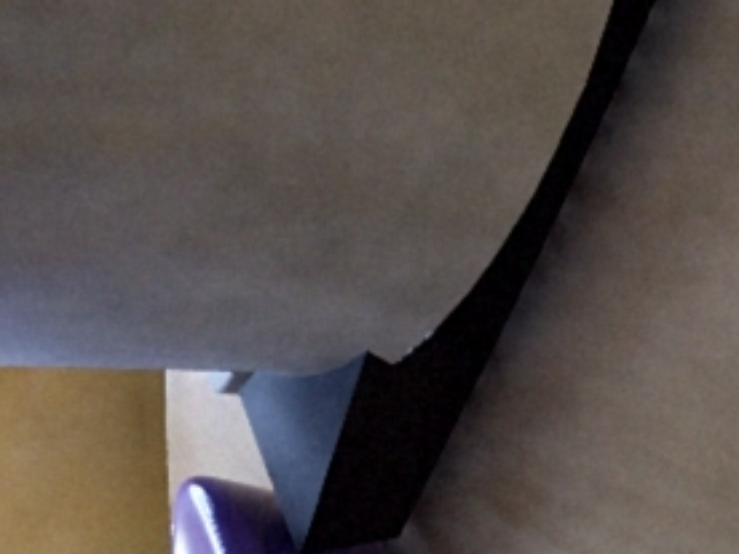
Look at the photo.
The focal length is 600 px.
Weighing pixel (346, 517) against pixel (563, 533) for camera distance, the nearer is pixel (563, 533).
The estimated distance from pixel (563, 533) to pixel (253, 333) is 5.0 centimeters.
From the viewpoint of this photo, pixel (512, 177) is 5.6 centimeters away.
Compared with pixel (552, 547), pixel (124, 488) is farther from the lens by 48.9 centimeters.
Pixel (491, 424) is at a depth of 9.0 centimeters.
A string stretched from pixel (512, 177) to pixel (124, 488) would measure 61.8 centimeters.
